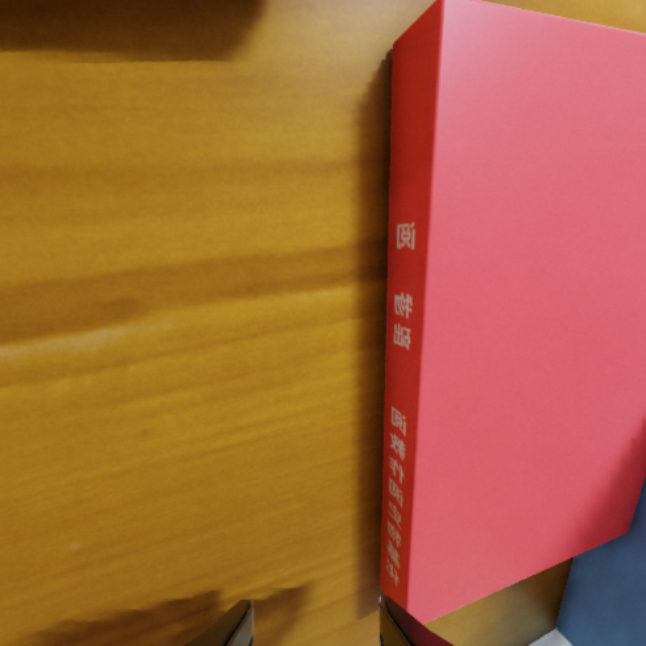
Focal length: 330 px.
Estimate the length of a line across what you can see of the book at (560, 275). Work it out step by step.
Physical size ≈ 23.9 cm
Endpoints: (554, 565), (566, 18)
Size in pixels = √((566 - 554)² + (565 - 18)²) = 547 px
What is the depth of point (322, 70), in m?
0.104
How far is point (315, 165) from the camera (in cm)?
11.1
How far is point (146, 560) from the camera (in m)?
0.132
